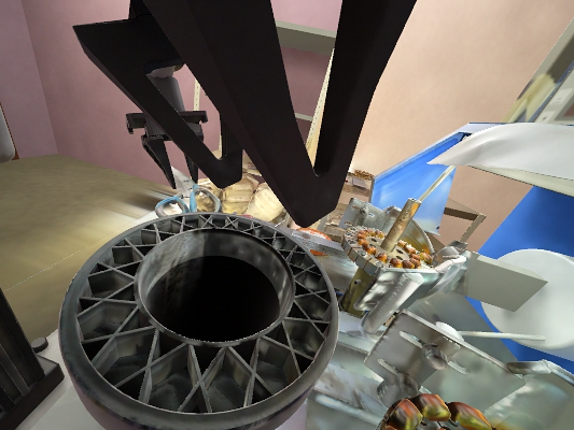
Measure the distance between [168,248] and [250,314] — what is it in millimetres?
111

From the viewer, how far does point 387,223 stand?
1.351ft

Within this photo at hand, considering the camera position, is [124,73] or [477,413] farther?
[477,413]

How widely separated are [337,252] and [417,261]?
158 millimetres

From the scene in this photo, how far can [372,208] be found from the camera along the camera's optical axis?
0.413 m

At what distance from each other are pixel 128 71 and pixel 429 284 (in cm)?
31.7

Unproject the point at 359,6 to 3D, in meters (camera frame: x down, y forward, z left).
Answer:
(-0.043, 0.045, -0.014)

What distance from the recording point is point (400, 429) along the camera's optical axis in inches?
5.10

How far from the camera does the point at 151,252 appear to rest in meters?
0.129

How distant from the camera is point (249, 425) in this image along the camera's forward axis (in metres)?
0.073

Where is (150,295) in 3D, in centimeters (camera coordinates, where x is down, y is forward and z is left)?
(5.7, 13.5, 9.8)

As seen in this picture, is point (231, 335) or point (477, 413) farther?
point (231, 335)

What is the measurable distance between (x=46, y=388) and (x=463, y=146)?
117.9 centimetres

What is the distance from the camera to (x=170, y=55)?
0.263 feet

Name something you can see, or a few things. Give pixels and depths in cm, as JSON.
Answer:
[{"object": "stator", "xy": [364, 249], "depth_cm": 31.8}, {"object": "black round spool", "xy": [150, 358], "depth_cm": 8.0}, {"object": "metal fixture", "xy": [383, 301], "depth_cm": 25.0}, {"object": "blue handled scissors", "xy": [180, 178], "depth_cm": 31.9}]

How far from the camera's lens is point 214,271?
0.195m

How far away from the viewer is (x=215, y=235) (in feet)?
0.582

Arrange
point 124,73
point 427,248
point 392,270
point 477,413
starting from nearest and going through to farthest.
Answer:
point 124,73 < point 477,413 < point 392,270 < point 427,248
